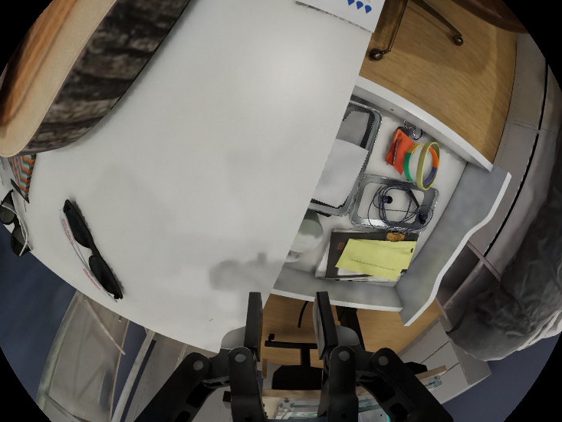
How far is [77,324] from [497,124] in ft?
7.173

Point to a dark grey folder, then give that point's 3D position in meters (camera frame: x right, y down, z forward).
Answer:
(336, 239), at (0.087, 0.045, 0.326)

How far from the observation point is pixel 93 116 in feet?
0.330

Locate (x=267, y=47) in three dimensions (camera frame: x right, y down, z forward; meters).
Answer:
(-0.008, -0.102, 0.105)

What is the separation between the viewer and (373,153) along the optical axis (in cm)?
27.3

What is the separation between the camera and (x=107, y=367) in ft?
1.740

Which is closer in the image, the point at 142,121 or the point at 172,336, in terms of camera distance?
the point at 142,121

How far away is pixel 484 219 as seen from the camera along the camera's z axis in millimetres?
215

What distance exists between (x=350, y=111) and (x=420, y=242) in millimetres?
275

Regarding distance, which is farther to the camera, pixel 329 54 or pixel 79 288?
pixel 79 288

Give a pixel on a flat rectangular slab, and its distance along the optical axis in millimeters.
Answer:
(322, 268), 353 millimeters

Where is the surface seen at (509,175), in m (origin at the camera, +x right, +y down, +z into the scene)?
(0.333, -0.052, 0.177)

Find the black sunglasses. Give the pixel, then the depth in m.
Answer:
(103, 278), 0.205 m

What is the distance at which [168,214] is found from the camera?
160 millimetres

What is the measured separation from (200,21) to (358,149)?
0.727 feet

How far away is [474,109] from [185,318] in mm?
1403

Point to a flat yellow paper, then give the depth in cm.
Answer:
[359, 252], 32.6 cm

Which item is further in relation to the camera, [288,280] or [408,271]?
[408,271]

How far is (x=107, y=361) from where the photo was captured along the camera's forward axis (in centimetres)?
54.8

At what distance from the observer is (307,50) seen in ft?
0.345

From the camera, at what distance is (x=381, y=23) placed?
580 mm
